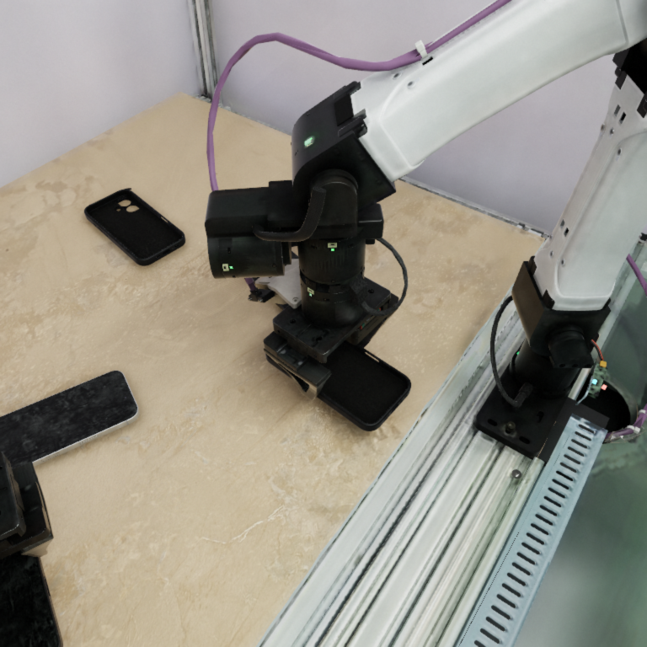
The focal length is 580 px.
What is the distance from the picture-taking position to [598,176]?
1.428ft

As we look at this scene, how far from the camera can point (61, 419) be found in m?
0.591

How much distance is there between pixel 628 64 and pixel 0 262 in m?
0.736

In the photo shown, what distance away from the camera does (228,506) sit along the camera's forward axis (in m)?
0.544

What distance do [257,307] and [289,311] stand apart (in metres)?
0.183

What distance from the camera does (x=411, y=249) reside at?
79.2 centimetres

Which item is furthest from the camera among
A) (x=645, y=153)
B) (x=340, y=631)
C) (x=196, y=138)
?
(x=196, y=138)

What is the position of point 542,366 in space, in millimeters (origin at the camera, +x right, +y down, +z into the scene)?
(225, 44, 591)

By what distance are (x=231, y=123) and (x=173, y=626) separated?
2.609ft

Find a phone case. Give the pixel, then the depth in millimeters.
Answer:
(136, 237), 790 millimeters

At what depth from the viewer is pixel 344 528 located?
551 mm

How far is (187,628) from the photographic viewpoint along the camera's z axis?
47.5cm

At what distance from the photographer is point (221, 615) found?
1.580 feet

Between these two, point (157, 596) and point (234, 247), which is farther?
point (157, 596)

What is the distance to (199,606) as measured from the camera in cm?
48.6

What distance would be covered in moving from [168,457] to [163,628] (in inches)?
6.22

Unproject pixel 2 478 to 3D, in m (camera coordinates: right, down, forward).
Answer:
(-0.223, 0.108, 0.401)

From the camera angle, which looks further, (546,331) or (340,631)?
(546,331)
